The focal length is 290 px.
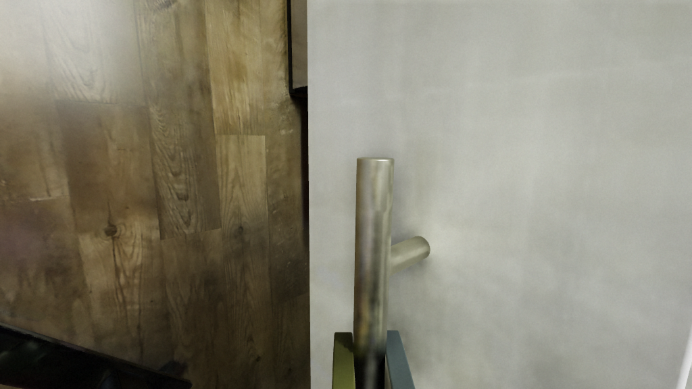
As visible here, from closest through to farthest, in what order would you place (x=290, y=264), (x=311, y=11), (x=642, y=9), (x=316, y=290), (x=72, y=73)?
(x=642, y=9), (x=311, y=11), (x=316, y=290), (x=72, y=73), (x=290, y=264)

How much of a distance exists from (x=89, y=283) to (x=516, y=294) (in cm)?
86.0

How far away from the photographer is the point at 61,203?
23.75 inches

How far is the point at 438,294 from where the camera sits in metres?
0.115

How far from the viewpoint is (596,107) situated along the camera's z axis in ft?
0.248

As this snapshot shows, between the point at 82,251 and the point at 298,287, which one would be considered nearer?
the point at 82,251

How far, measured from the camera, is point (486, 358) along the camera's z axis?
10.4 centimetres

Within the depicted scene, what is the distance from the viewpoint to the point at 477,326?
0.346ft

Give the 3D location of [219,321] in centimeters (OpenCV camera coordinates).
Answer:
(-38.5, 38.7, 88.1)

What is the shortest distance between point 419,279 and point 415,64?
8.6 centimetres

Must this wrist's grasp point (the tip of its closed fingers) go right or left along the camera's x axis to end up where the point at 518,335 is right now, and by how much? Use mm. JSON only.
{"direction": "right", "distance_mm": 49}

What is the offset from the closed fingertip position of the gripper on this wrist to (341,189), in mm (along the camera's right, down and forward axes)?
(-11, -67, 32)

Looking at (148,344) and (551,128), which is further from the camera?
(148,344)

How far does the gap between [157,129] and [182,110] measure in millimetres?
75

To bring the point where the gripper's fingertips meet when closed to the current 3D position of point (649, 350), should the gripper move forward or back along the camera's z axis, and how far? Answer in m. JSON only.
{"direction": "back", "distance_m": 0.043}

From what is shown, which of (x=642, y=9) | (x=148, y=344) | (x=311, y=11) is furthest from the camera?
(x=148, y=344)

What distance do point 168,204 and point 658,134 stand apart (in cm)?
85.7

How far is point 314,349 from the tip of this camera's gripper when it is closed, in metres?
0.080

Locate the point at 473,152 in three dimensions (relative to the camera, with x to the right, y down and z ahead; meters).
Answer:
(0.044, -0.014, 0.099)

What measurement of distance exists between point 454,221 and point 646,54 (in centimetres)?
6.5

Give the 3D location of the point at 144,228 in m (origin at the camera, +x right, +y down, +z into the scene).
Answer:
(-0.494, 0.084, 0.713)

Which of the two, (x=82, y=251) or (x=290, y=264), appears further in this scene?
(x=290, y=264)

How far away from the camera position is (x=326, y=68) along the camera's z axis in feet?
0.479

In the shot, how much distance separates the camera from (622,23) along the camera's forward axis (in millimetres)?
71

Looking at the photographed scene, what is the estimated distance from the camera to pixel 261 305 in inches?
38.59

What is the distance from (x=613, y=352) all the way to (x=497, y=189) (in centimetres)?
5.3

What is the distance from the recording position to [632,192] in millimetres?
73
